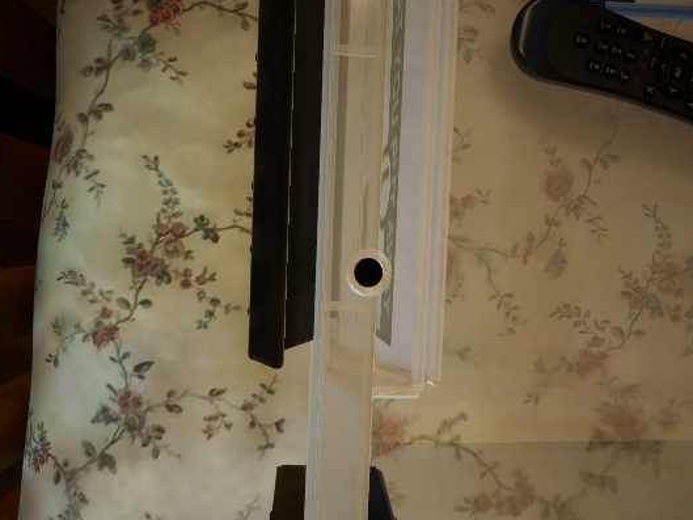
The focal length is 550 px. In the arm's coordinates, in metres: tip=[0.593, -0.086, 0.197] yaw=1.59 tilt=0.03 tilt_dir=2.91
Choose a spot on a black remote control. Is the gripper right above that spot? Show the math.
Black remote control: pixel (681, 76)
Where the gripper would land: (311, 331)
Error right in the image: about 0.237 m
Error up in the image: about 0.164 m
Image right, in the arm's axes = (cos(yaw), sin(yaw)) = (cos(1.59), sin(1.59)) = (-0.019, 1.000)
Image up, in the arm's axes = (-sin(yaw), cos(yaw)) = (-1.000, -0.019)
Move = error right * image right + error up * image up = 0.237 * (-0.019, 1.000) + 0.164 * (-1.000, -0.019) = (-0.169, 0.234) m
New position = tip + move = (0.593, -0.086) + (-0.169, 0.234) = (0.424, 0.148) m
Length of the move = sqrt((-0.169)^2 + 0.234^2) = 0.289 m
Lined up (within 0.02 m)? 0.289 >= 0.02, so no
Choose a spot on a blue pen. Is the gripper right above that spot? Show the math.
Blue pen: pixel (639, 12)
Where the gripper would land: (311, 331)
Error right in the image: about 0.219 m
Error up in the image: about 0.211 m
Image right, in the arm's axes = (cos(yaw), sin(yaw)) = (cos(1.59), sin(1.59)) = (-0.019, 1.000)
Image up, in the arm's axes = (-sin(yaw), cos(yaw)) = (-1.000, -0.019)
Move = error right * image right + error up * image up = 0.219 * (-0.019, 1.000) + 0.211 * (-1.000, -0.019) = (-0.215, 0.215) m
New position = tip + move = (0.593, -0.086) + (-0.215, 0.215) = (0.378, 0.129) m
Length of the move = sqrt((-0.215)^2 + 0.215^2) = 0.304 m
Lined up (within 0.02 m)? 0.304 >= 0.02, so no
